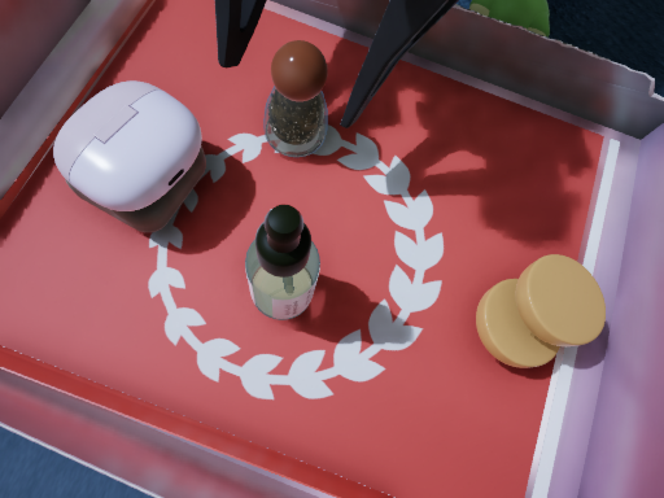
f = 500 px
**Is distance camera to the tan round lid at [554, 310] smaller than 100 mm?**
Nope.

**What depth does the camera see the white earbud case at [147, 135] at?**
The depth of the white earbud case at [147, 135] is 192 mm.

**What's the distance to pixel [156, 314] from the camera position?**
The picture puts pixel [156, 314] at a depth of 216 mm.

